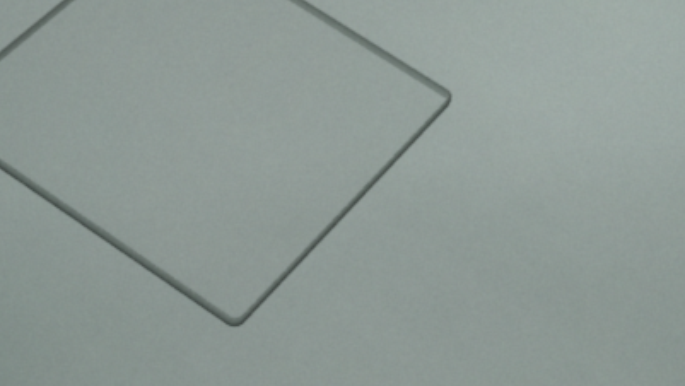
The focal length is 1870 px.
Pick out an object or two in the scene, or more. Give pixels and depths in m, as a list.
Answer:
- square clear divider (274, 130): 0.248 m

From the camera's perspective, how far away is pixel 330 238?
9.50 inches

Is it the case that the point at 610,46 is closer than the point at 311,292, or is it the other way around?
the point at 311,292

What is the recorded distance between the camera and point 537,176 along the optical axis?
253 mm

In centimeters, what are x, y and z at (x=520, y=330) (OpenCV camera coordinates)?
(2.3, 1.7, 23.7)

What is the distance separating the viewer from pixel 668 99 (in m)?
0.266

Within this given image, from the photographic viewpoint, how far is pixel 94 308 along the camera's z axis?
0.229 meters

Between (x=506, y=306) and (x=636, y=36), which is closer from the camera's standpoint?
(x=506, y=306)

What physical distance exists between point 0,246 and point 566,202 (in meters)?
0.075

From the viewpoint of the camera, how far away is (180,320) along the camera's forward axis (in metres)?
0.230

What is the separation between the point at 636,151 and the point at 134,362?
7.9cm

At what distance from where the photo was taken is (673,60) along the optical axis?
0.271 metres

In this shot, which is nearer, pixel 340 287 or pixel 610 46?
pixel 340 287

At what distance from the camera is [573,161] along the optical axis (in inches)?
10.08

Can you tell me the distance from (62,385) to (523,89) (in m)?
0.081

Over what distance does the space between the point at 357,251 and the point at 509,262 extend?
0.020m

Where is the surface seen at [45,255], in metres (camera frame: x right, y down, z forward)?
(-0.037, 0.008, 0.233)

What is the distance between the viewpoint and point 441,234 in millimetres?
244
